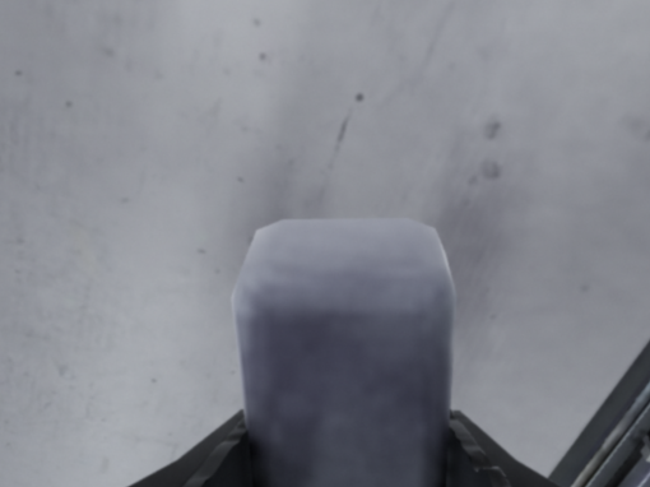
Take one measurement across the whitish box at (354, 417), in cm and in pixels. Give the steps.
Actual span ≈ 3.8 cm
Edges: (245, 417), (449, 417)
Apparent span = 449 - 245 = 204 px
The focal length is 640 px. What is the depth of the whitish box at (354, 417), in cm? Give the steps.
Distance = focal length * actual span / apparent span = 640 * 3.8 / 204 = 11.9 cm
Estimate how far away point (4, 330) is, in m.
0.268
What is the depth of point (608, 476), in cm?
34.7
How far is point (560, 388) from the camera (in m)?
0.291
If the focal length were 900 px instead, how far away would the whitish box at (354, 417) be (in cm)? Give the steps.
Distance = focal length * actual span / apparent span = 900 * 3.8 / 204 = 16.8 cm
